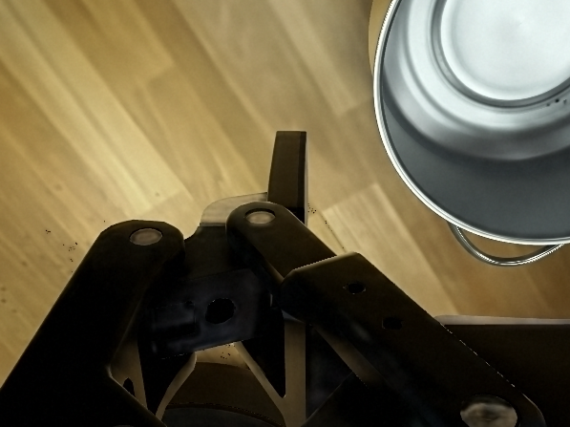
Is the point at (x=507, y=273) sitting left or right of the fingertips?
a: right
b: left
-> a
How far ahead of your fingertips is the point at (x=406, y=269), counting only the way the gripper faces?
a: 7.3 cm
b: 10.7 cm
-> b
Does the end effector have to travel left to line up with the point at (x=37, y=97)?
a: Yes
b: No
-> a
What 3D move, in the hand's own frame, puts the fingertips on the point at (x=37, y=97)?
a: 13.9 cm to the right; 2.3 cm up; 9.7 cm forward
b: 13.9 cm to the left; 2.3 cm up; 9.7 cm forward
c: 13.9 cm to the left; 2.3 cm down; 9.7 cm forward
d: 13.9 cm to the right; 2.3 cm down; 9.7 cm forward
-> c
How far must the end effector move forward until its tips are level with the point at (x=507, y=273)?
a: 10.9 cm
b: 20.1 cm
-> a
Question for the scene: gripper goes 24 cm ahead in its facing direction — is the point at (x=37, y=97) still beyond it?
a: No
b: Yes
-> a
